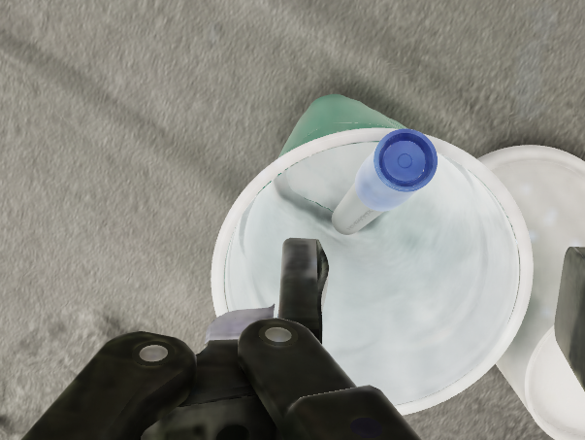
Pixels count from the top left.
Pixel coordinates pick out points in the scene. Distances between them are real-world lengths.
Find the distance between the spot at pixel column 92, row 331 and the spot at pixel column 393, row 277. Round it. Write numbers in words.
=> Sixteen centimetres.
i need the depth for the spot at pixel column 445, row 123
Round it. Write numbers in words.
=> Thirty-five centimetres.
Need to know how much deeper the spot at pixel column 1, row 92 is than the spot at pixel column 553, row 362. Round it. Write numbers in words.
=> Eight centimetres.
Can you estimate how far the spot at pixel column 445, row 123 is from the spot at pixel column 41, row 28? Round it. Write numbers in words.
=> Eighteen centimetres.
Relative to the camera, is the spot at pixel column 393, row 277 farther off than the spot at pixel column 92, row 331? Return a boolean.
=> False
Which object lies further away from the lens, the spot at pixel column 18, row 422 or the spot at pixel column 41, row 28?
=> The spot at pixel column 18, row 422.
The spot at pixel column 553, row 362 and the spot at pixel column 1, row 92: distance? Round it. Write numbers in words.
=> Twenty-five centimetres.
